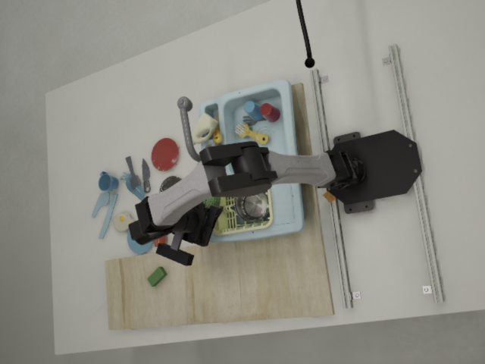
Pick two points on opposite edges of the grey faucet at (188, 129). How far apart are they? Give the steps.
True span ~ 15.3 cm
Opposite edges: (183, 96), (193, 159)
Apparent span = sqrt((193 - 183)**2 + (159 - 96)**2) = 64 px
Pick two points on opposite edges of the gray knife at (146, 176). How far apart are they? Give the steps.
True span ~ 10.6 cm
Opposite edges: (145, 160), (147, 193)
Apparent span = sqrt((147 - 145)**2 + (193 - 160)**2) = 33 px
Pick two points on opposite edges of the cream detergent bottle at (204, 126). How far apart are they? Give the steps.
True span ~ 9.2 cm
Opposite edges: (195, 144), (211, 116)
Apparent span = sqrt((211 - 195)**2 + (144 - 116)**2) = 32 px
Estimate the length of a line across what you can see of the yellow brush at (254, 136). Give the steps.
True span ~ 9.5 cm
Opposite edges: (236, 127), (267, 142)
Apparent span = sqrt((267 - 236)**2 + (142 - 127)**2) = 34 px
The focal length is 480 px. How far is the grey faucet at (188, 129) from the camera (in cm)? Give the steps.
Distance from the camera = focal length * true span / apparent span = 480 * 15.3 / 64 = 114.8 cm
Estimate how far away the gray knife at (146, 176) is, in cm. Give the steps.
Distance from the camera = focal length * true span / apparent span = 480 * 10.6 / 33 = 154.2 cm
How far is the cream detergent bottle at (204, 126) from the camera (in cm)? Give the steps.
Distance from the camera = focal length * true span / apparent span = 480 * 9.2 / 32 = 138.0 cm
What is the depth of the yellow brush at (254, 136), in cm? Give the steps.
Distance from the camera = focal length * true span / apparent span = 480 * 9.5 / 34 = 134.1 cm
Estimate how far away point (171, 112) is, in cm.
150.4
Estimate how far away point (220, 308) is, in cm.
132.1
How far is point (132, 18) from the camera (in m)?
2.66
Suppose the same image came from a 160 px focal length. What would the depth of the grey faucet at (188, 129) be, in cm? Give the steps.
Distance from the camera = focal length * true span / apparent span = 160 * 15.3 / 64 = 38.2 cm
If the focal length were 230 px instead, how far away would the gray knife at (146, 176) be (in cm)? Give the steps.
Distance from the camera = focal length * true span / apparent span = 230 * 10.6 / 33 = 73.9 cm
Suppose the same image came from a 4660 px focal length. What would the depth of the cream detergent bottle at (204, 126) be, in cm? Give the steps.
Distance from the camera = focal length * true span / apparent span = 4660 * 9.2 / 32 = 1339.8 cm
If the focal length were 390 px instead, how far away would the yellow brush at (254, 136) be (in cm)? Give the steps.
Distance from the camera = focal length * true span / apparent span = 390 * 9.5 / 34 = 109.0 cm
